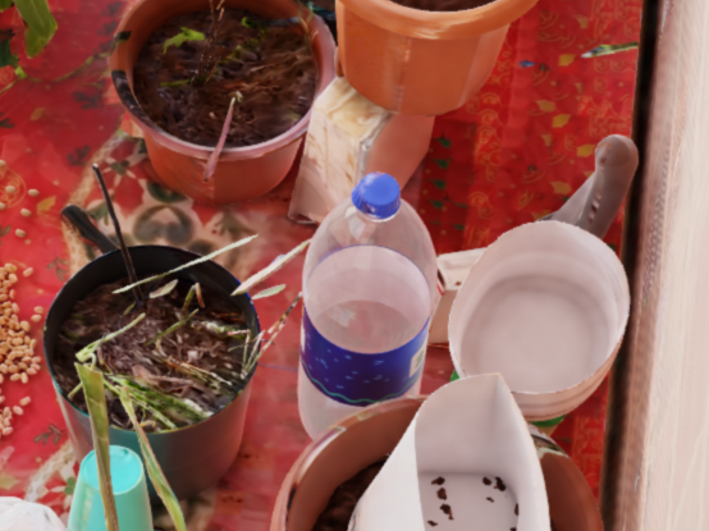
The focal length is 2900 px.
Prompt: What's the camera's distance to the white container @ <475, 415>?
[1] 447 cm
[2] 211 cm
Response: 2

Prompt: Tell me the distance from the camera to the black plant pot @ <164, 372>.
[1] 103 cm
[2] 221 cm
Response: 2

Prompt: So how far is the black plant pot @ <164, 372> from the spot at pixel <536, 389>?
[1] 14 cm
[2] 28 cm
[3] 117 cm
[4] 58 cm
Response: 2

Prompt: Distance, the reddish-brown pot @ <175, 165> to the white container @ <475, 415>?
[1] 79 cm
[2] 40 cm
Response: 2

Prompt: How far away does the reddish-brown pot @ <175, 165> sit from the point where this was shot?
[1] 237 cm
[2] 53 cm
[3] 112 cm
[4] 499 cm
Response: 1

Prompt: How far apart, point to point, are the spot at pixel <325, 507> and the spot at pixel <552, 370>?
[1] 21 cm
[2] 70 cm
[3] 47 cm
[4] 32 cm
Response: 1

